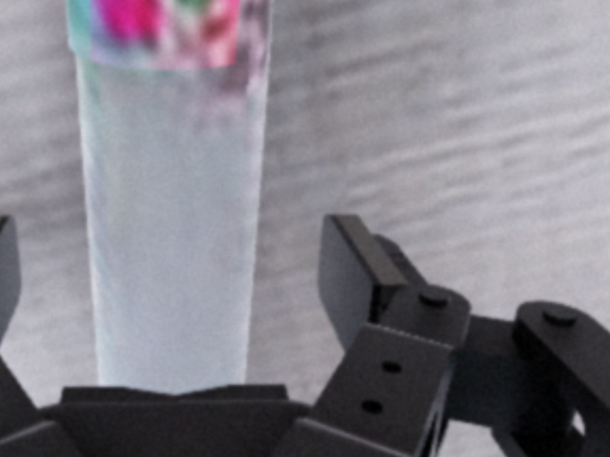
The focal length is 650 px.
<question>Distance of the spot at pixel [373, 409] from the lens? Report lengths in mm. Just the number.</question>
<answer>81</answer>
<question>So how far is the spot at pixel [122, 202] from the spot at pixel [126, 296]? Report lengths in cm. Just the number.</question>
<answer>2.4</answer>
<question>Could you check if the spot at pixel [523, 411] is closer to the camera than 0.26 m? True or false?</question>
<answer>true</answer>
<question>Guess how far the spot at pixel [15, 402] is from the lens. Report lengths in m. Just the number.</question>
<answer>0.072</answer>
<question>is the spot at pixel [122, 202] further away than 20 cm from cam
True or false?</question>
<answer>false</answer>
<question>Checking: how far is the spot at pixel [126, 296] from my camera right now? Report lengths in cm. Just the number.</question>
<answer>14.0</answer>
